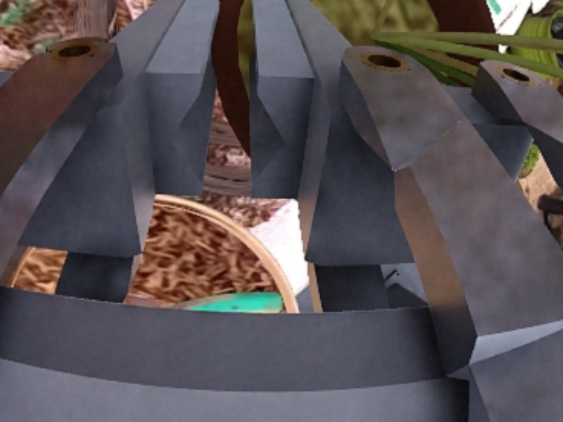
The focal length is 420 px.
Checking: how far is the surface at (438,63) from my camera right now? No need to be exact. approximately 4 inches
Answer this for the image: the surface at (427,0) closer to the camera than the surface at (48,389)? Return a boolean. false
How far does the surface at (481,25) lie from the point of view of this shot? No need to be exact. approximately 5 inches
depth of the surface at (81,237)
No need to be exact. approximately 2 inches
I want the one farther from the camera, the surface at (296,179) or the surface at (343,412). the surface at (296,179)
What is the Euclidean distance between the surface at (438,63) and the surface at (343,412)? No need to be exact. approximately 4 inches
